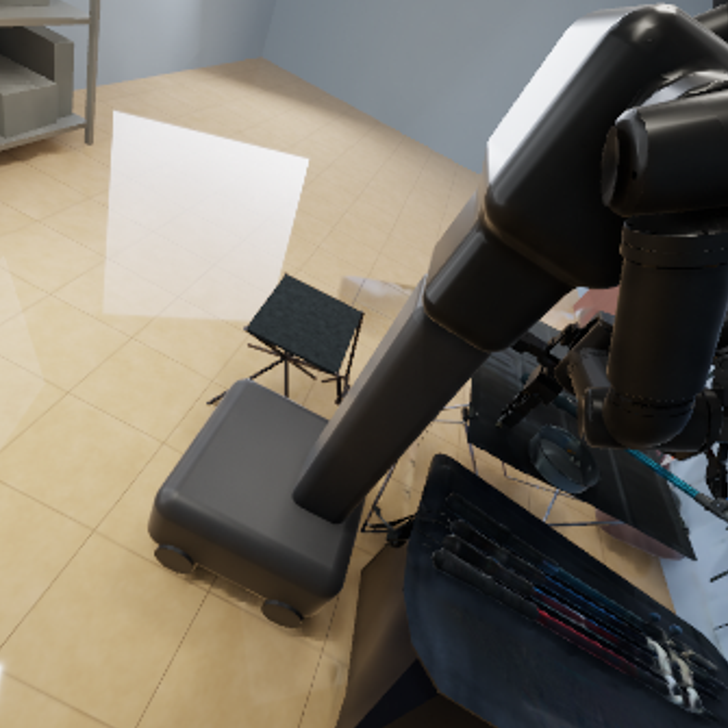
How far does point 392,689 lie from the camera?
31.68 inches

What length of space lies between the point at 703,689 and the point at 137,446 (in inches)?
52.68

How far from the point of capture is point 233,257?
2.074 meters

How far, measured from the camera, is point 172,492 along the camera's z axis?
0.922 m

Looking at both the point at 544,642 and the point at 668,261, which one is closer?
the point at 668,261

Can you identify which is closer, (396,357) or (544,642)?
(396,357)

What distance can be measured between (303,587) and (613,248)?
0.827 metres

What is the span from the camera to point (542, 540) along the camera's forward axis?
103.1cm

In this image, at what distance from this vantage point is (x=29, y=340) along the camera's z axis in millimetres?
1278

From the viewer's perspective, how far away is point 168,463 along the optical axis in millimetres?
1214

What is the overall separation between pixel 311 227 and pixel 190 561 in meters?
2.045

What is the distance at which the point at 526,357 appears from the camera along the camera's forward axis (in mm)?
1405

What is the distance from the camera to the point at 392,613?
3.038ft

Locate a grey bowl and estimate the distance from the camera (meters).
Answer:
[548,453], 1.106 meters

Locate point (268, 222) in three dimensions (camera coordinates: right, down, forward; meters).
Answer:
(-0.537, -0.731, 2.448)

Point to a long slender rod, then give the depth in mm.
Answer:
(466, 555), 865 mm

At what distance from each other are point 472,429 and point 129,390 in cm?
98.7

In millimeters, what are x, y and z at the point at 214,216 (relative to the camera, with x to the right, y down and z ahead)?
(-766, -716, 2252)

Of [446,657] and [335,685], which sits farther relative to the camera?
[335,685]
